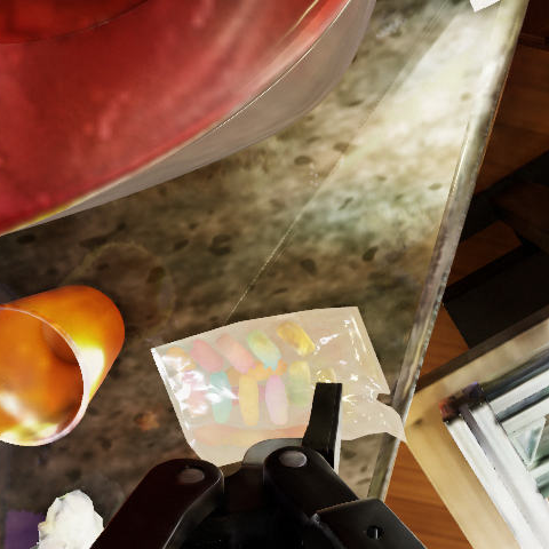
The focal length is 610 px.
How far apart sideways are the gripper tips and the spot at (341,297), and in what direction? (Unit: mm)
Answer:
left by 43 millimeters
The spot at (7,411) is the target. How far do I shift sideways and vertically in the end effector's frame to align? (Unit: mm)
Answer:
left by 234 millimeters and down by 84 millimeters
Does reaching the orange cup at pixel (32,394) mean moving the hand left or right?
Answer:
left
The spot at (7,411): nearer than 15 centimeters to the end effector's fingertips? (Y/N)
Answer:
N
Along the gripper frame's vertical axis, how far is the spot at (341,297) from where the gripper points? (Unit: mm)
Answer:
down by 35 millimeters
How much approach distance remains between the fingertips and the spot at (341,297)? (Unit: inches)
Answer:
9.3 inches
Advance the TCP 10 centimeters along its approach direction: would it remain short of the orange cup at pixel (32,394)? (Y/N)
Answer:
Y
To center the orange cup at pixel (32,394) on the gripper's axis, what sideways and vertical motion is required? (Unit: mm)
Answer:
left by 231 millimeters and down by 83 millimeters
